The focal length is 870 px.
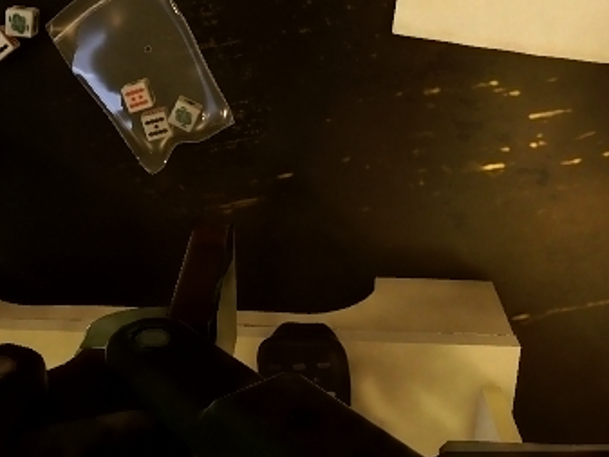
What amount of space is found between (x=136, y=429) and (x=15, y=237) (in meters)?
0.507

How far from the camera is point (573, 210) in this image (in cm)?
58.3

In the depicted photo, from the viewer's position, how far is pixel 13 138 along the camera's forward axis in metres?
0.559

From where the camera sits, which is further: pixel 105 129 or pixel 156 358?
pixel 105 129

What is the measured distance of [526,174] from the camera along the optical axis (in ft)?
1.881

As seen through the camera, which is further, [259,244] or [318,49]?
[259,244]

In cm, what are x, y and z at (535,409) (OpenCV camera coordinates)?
(16.7, 13.0, 64.0)

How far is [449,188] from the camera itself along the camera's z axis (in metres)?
0.576

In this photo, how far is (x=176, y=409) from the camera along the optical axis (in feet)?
0.321

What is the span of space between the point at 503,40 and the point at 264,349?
240mm

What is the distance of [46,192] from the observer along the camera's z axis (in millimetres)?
573

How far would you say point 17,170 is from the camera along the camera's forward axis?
56.7 cm

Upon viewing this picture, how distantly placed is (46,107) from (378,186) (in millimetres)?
220

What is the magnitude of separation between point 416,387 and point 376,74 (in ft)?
0.636

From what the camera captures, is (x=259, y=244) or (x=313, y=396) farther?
(x=259, y=244)

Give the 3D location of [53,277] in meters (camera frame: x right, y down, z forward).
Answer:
(-0.170, 0.033, 0.596)

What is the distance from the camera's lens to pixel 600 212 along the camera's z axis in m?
0.584
